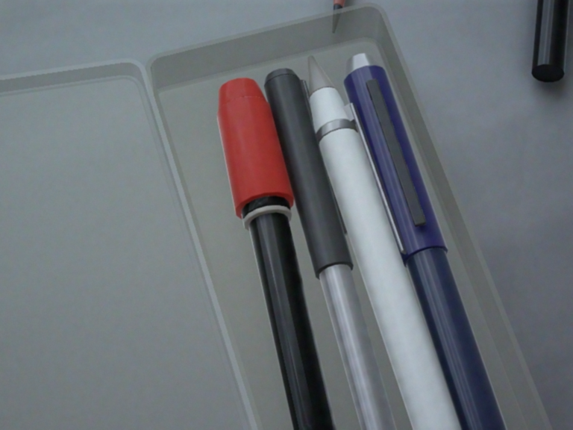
What's the depth of the white pen near (330, 132) in this frame in centimetres?
approx. 44.7 centimetres

How far does the spot at (306, 405) lie from the point of view of this shot in centimetres?
approx. 40.9 centimetres

What's the camera depth reading for the spot at (346, 151) in centimetres?
approx. 44.4 centimetres

Report the depth value at the spot at (340, 148). (Unit: centimetres)
approx. 44.5 centimetres

Is the spot at (404, 169) more than 100 centimetres from where the picture was taken?
no

